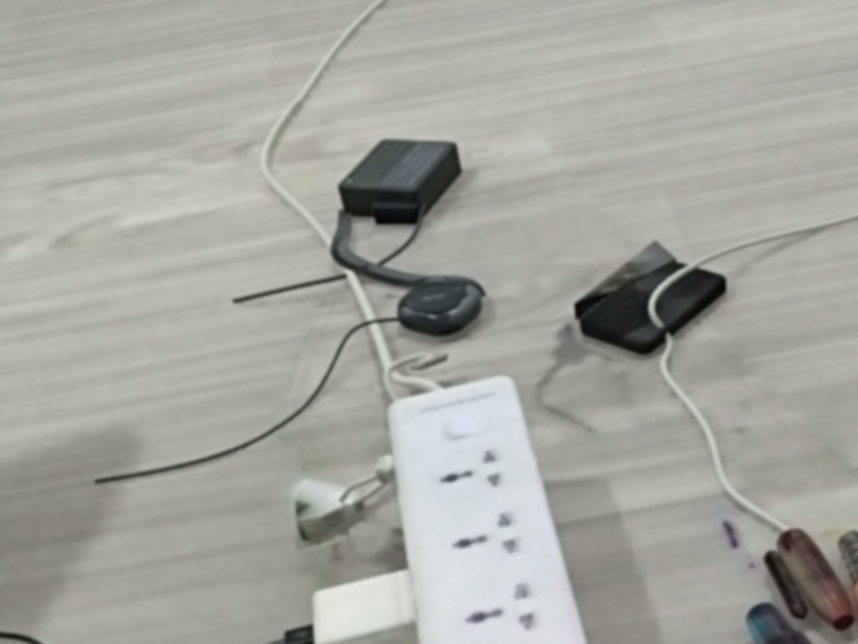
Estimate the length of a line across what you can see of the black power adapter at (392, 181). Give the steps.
Physical span ≈ 9.1 cm
Endpoints: (340, 181), (454, 181)
Span in pixels = 454 - 340 = 114 px
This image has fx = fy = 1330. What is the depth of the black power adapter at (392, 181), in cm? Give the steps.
Distance = focal length * physical span / span in pixels = 1330 * 9.1 / 114 = 106.2 cm
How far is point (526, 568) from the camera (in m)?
0.60
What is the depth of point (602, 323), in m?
0.87
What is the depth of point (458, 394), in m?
0.72
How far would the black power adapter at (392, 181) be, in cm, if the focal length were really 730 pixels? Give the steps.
Distance = focal length * physical span / span in pixels = 730 * 9.1 / 114 = 58.3 cm
